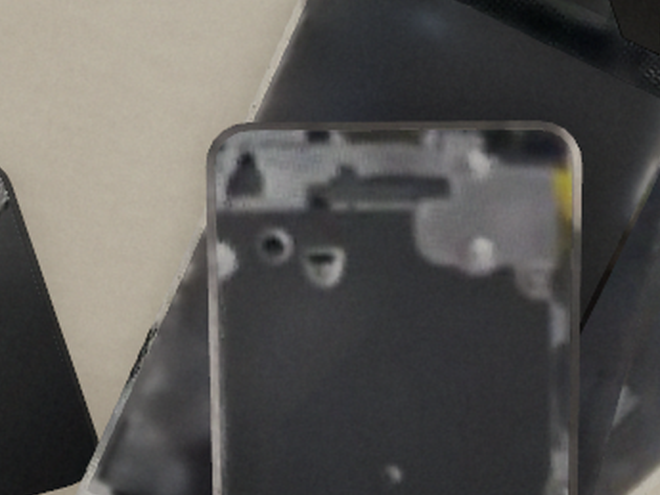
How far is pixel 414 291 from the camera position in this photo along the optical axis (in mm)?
121

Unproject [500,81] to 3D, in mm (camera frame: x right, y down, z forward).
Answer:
(33, -32, 118)

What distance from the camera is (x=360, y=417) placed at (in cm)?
12.5

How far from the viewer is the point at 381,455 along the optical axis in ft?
0.412

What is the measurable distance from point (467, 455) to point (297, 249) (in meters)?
0.052

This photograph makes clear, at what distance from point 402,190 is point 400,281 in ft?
0.057

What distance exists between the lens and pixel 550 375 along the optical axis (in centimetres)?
12.1

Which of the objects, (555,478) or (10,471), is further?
(10,471)

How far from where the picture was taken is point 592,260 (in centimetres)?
12.1

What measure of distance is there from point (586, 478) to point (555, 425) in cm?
1.8

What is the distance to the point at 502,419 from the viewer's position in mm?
123

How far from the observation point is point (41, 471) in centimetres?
14.6

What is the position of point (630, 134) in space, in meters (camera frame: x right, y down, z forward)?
(0.058, -0.022, 0.118)

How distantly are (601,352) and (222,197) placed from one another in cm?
8.1

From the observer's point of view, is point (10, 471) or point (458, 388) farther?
point (10, 471)

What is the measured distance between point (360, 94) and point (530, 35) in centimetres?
3.4

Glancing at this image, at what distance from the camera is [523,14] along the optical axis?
0.381ft

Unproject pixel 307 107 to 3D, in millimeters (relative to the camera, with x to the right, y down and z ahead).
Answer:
(-4, -27, 122)

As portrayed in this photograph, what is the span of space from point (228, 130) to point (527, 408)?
77mm

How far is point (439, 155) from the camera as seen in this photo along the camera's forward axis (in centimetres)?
11.8
